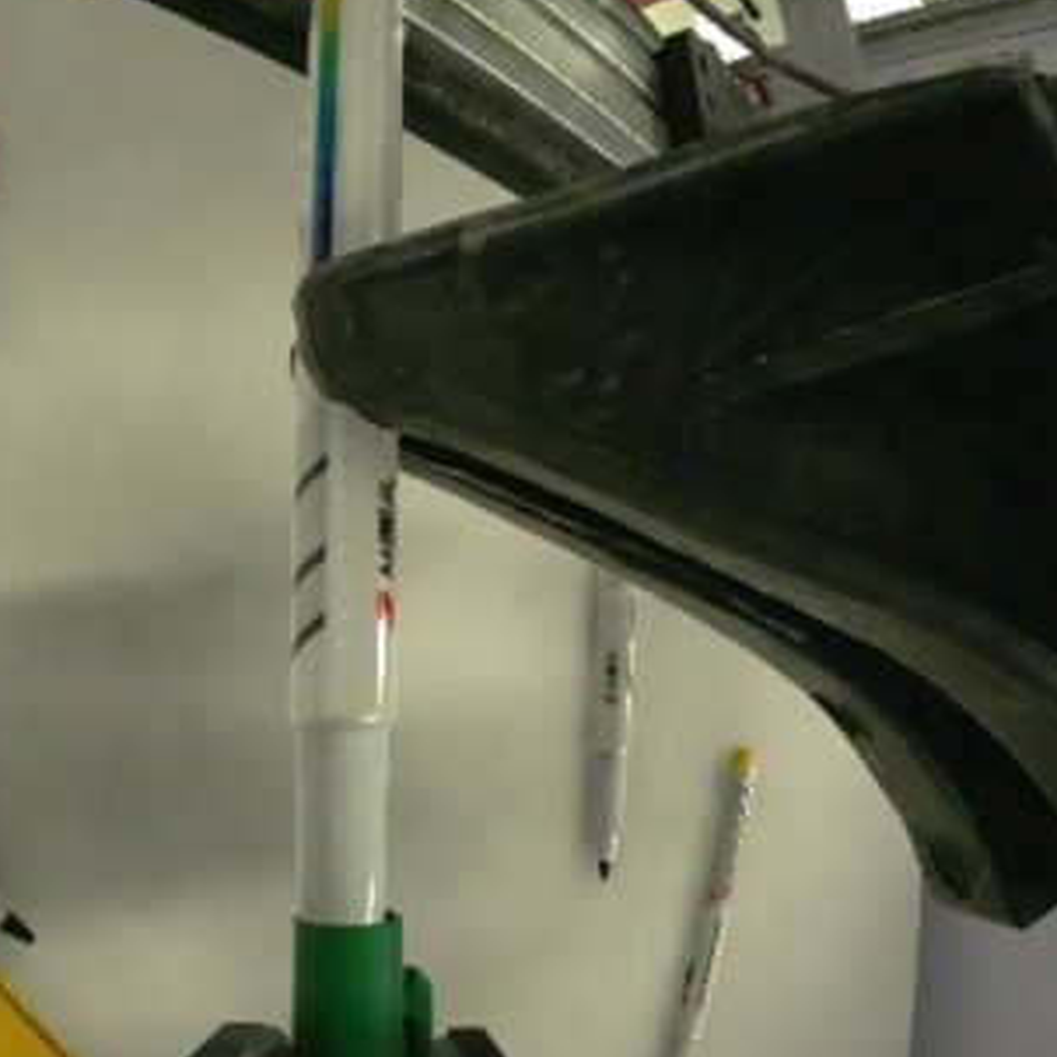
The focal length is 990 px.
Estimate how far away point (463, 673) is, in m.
0.222
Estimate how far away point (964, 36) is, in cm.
56.6
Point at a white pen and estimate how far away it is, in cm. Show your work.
Pixel: (341, 736)
Edges: (344, 406), (344, 924)
Size in the image = 924 − 406 = 518 px
Real size ≈ 4.9 cm
Distance from the camera = focal length × real size ÷ size in the image = 990 × 4.9 ÷ 518 = 9.4 cm
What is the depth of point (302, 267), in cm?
9.4
